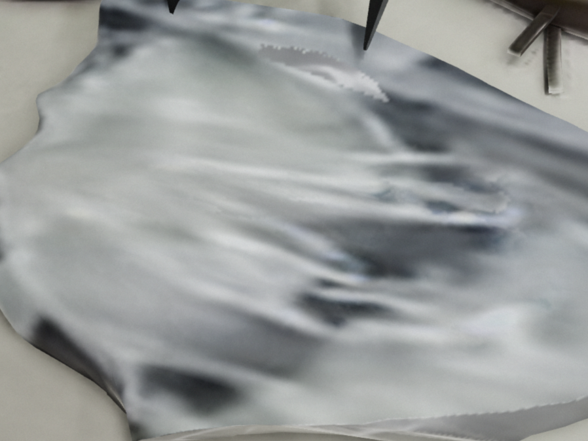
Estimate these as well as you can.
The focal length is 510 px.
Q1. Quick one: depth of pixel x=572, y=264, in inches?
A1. Approx. 8.7 inches

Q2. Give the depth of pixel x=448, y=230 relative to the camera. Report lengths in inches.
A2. Approx. 9.0 inches

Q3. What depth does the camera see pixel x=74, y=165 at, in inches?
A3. Approx. 8.6 inches

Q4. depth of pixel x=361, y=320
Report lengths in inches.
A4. Approx. 7.9 inches

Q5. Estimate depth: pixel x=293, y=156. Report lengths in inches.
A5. Approx. 9.6 inches

